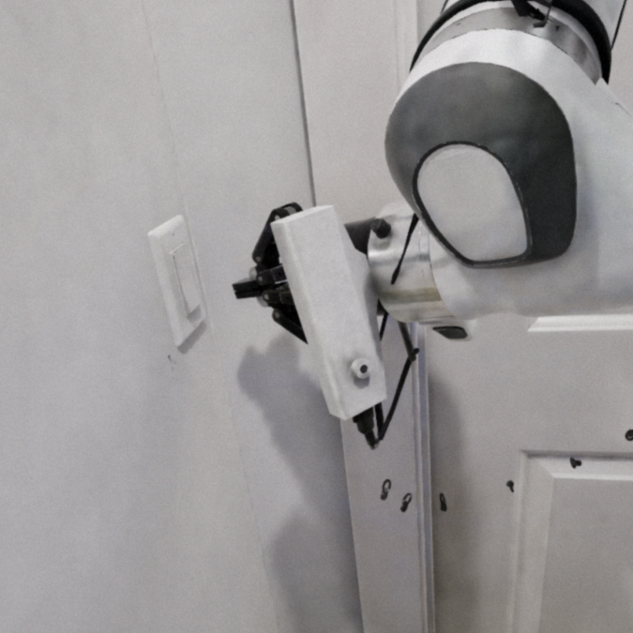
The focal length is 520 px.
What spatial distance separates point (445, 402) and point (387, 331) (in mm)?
202

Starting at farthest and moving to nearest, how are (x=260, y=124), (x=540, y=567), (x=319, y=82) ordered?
(x=540, y=567)
(x=260, y=124)
(x=319, y=82)

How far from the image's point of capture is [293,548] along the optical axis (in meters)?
0.724

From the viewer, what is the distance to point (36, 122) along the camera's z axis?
329mm

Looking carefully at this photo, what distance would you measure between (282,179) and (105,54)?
0.182 metres

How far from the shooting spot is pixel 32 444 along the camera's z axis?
0.313m

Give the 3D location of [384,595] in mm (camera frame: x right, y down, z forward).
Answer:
(93, 383, 711)

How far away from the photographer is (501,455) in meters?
0.712

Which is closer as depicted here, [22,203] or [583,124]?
[583,124]

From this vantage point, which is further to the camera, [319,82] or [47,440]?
[319,82]

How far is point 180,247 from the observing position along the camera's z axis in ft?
1.653

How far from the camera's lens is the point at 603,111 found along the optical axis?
0.234m

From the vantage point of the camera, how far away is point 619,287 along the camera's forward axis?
0.888 feet

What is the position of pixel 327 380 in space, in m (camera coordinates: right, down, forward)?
(0.007, 0.041, 0.334)

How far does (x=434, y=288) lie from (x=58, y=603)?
31.5 centimetres

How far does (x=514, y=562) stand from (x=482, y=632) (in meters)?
0.170

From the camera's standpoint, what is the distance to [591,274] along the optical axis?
0.888 ft
